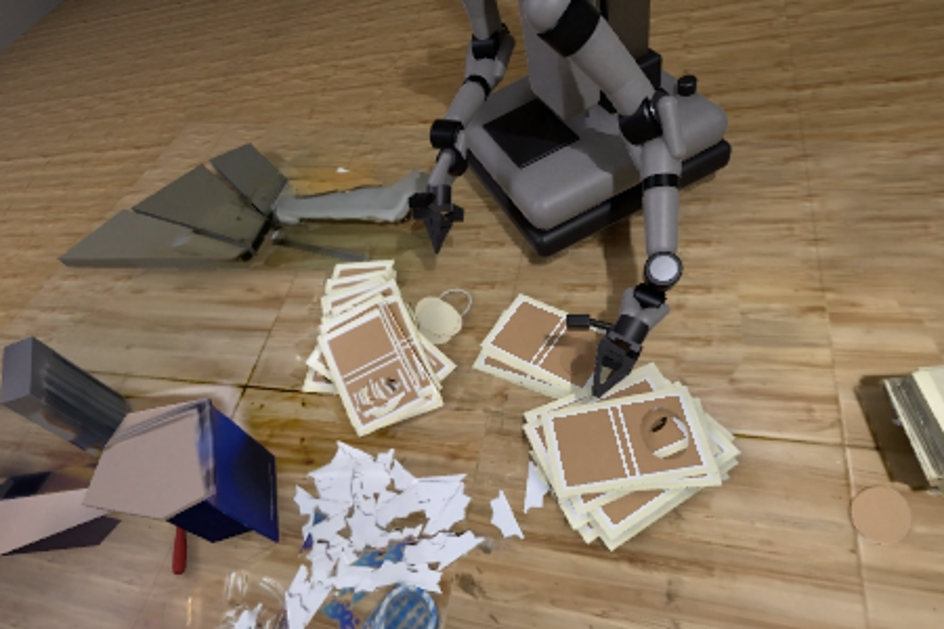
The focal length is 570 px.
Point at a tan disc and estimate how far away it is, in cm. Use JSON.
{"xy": [886, 512], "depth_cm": 87.3}
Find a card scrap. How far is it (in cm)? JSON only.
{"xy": [372, 537], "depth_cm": 107.2}
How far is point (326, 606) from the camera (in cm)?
102.5
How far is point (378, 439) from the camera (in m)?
1.192
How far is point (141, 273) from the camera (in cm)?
175.0
